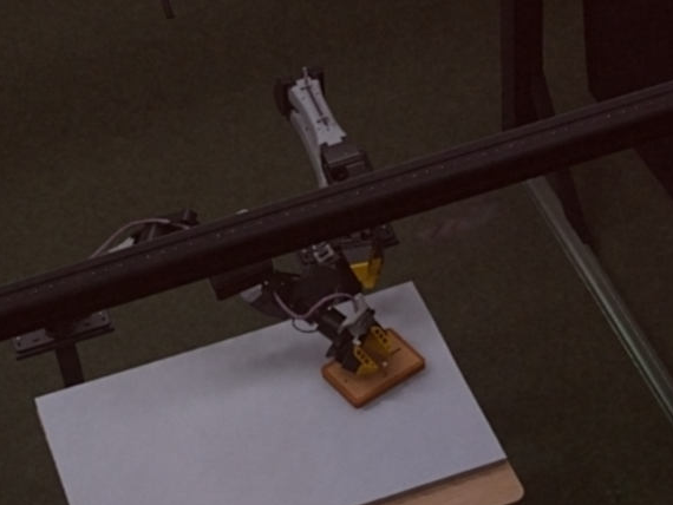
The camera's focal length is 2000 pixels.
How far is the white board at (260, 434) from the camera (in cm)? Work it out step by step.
Real size ~ 79.9 cm
Edges: (67, 497), (459, 370)
Size in the image = sqrt((459 - 67)**2 + (497 - 370)**2) = 412 px
Distance = focal length * real size / size in the image = 2000 * 79.9 / 412 = 387.9 cm
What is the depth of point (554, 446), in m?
4.495
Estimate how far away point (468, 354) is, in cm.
471.0
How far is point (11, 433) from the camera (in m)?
4.727
